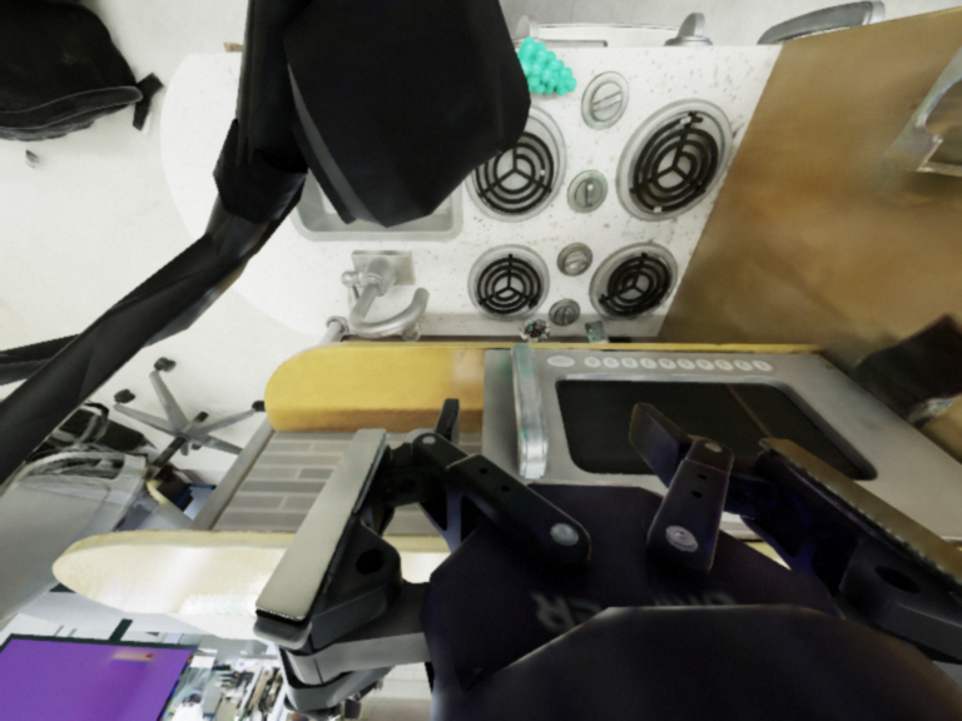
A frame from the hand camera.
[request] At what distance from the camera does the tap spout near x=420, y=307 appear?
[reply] 36.9 centimetres
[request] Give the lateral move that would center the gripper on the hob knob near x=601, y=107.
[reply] right by 10.0 centimetres
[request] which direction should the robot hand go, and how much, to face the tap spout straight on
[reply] left by 10.8 centimetres / up by 2.3 centimetres
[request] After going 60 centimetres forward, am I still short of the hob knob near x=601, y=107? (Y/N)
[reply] N
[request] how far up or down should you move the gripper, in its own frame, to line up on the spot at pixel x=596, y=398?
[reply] down by 3.4 centimetres
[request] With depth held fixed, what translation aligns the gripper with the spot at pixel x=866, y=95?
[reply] right by 28.4 centimetres / up by 20.6 centimetres
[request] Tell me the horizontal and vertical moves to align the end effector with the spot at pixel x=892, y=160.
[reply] right by 25.2 centimetres / up by 14.1 centimetres
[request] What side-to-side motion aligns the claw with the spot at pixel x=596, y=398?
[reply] right by 6.2 centimetres
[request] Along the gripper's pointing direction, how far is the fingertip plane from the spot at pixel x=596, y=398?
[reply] 8.5 centimetres
